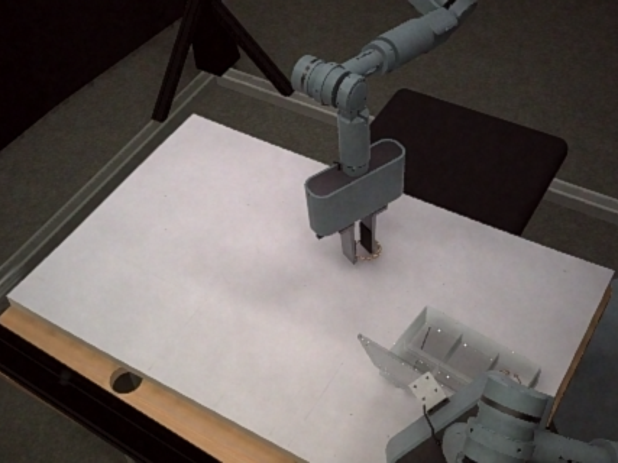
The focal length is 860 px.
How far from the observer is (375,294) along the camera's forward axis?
130.1 cm

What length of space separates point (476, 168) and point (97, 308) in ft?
2.68

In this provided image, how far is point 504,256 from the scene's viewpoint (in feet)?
4.38

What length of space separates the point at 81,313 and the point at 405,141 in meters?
0.80

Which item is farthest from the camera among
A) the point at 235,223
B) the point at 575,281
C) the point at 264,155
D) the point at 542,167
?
the point at 542,167

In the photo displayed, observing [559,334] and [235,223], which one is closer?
[559,334]

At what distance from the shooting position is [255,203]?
56.82 inches

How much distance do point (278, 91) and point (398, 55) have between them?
1531 mm

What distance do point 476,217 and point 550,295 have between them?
0.38 m

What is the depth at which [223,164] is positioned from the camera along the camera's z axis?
151.1 cm

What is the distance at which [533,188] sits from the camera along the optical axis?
1.68m

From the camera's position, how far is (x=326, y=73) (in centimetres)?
110.2

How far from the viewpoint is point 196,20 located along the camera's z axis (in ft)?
8.56

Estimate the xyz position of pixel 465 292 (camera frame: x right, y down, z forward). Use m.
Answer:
(0.235, 0.093, 1.293)

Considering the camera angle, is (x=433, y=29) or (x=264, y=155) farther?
(x=264, y=155)

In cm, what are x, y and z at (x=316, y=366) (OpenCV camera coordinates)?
(1.0, 19.3, 122.1)

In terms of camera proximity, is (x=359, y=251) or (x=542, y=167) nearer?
(x=359, y=251)

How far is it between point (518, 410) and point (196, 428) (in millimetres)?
614

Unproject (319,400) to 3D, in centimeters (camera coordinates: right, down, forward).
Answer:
(1.4, 23.3, 118.4)

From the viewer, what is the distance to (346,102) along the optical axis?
109.2 centimetres

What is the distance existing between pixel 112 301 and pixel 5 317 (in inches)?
6.89

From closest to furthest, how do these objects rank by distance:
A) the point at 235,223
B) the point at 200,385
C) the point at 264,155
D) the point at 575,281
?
the point at 200,385
the point at 575,281
the point at 235,223
the point at 264,155

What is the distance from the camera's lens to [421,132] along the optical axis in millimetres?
1805
